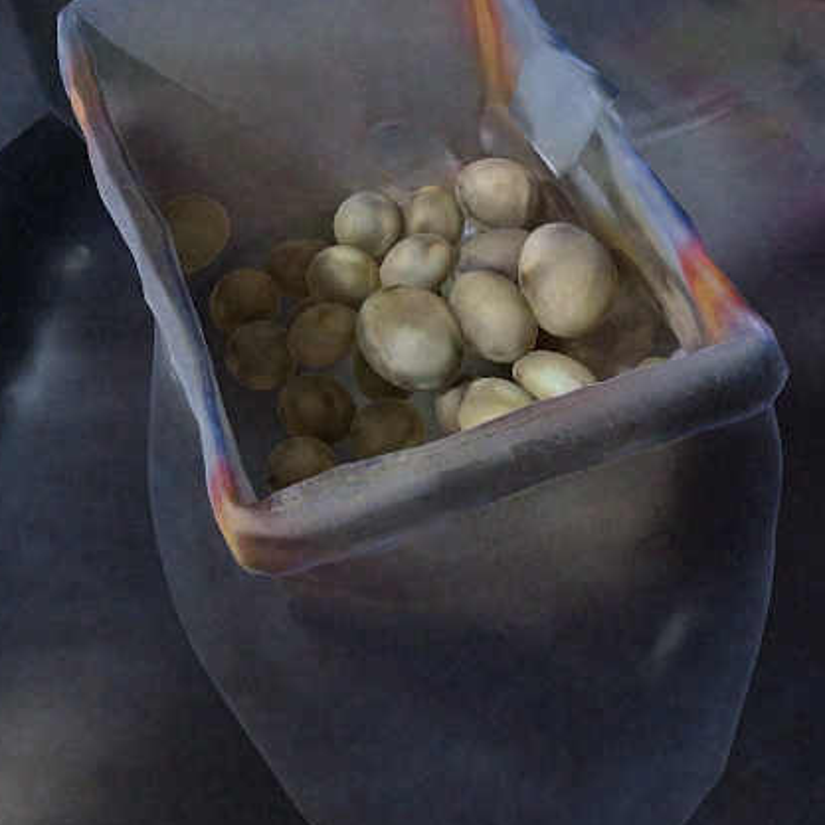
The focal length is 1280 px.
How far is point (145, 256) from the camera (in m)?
0.48
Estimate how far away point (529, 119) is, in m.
0.56
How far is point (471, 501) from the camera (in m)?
0.45
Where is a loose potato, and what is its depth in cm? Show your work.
Position in the image: (479, 305)
Edges: (473, 271), (516, 361)
Span in pixels = sqrt((516 - 473)^2 + (361 - 271)^2) = 100 px
Real span ≈ 4.9 cm
Depth = focal length * real span / span in pixels = 1280 * 4.9 / 100 = 62.7 cm
